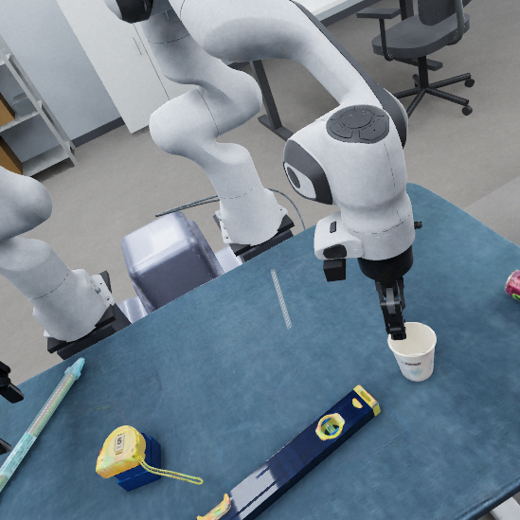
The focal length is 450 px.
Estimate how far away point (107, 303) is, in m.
1.122
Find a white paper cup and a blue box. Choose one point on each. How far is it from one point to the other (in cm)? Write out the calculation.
White paper cup: at (418, 342), depth ~ 75.4 cm
Blue box: at (124, 481), depth ~ 73.0 cm
Difference across the image ~ 53.5 cm
Depth difference = 75.4 - 73.0 = 2.4 cm
Total distance = sqrt(difference across the image**2 + depth difference**2) = sqrt(53.5**2 + 2.4**2) = 53.6 cm
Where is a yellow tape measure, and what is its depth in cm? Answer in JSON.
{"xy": [122, 446], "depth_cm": 71.5}
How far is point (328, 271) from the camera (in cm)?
59.1
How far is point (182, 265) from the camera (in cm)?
122.1
